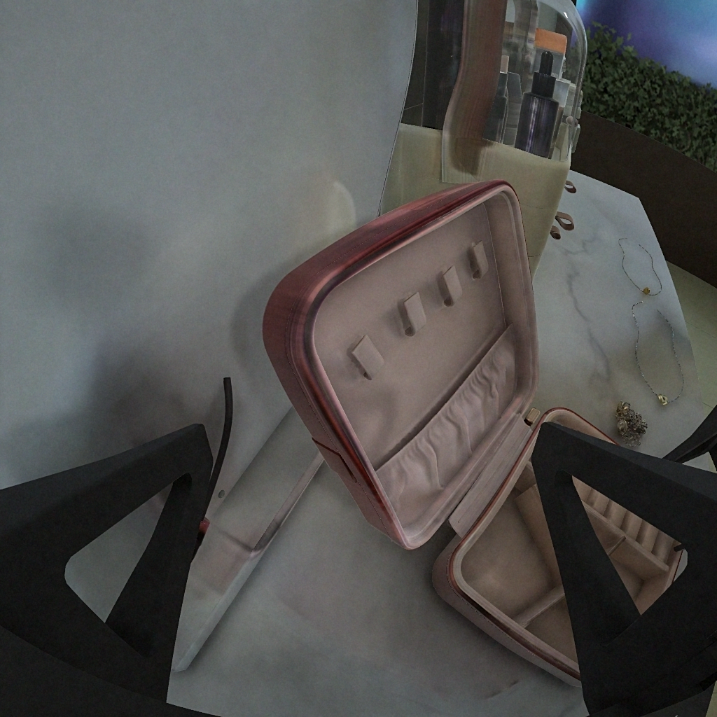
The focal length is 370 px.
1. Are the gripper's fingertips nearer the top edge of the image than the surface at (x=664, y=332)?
No.
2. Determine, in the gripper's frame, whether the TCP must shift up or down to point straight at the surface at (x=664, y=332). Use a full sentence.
To aim directly at the surface at (x=664, y=332), the end effector must shift, in its own frame, down.
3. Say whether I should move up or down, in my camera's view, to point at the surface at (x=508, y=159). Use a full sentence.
Per the wrist feed, pointing the jaws at the surface at (x=508, y=159) needs a move up.
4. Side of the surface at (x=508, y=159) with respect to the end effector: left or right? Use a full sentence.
From the hand's current position, the surface at (x=508, y=159) is to the right.
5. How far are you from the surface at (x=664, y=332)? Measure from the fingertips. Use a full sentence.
Right now, the surface at (x=664, y=332) is 43.0 cm from the gripper tips.
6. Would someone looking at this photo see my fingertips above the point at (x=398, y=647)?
Yes.
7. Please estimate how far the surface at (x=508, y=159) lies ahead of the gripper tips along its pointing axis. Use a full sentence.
To be level with the surface at (x=508, y=159), the gripper must still advance 22.0 cm.
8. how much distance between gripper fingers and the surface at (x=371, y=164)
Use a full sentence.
The gap between the jaw tips and the surface at (x=371, y=164) is about 19.3 cm.
